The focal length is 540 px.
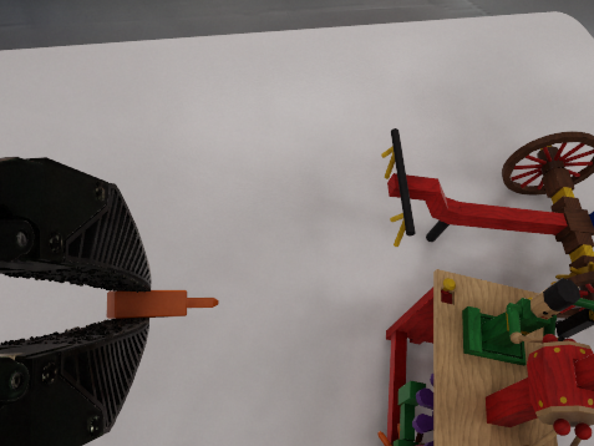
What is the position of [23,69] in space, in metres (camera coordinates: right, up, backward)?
(-0.247, 0.139, -0.507)

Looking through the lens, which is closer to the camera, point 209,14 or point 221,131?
point 221,131

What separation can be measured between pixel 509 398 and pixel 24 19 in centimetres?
170.0

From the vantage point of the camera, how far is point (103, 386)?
15.5 centimetres

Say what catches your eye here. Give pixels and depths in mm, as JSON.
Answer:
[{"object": "drum", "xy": [548, 358], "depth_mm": 262}, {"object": "orange pin", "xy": [171, 304], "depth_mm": 204}, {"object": "red bent bar", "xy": [513, 222], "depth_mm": 475}, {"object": "link", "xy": [565, 329], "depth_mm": 347}, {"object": "green drummer", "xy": [522, 322], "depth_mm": 307}, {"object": "axle", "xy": [579, 229], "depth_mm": 483}]

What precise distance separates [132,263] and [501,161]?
511 millimetres

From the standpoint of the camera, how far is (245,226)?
476 mm

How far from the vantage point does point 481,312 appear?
0.356 meters

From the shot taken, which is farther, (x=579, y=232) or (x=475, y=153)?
(x=475, y=153)

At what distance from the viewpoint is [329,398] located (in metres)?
0.415

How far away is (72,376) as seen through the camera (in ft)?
0.461

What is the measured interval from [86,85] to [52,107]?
3.9 centimetres

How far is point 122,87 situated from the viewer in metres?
0.522

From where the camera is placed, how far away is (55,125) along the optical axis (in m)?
0.484

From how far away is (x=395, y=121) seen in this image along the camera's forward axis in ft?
1.921

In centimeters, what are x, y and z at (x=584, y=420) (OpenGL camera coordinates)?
(14.2, -9.7, -25.5)

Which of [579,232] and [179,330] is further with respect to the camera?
[579,232]

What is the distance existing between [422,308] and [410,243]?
0.128m
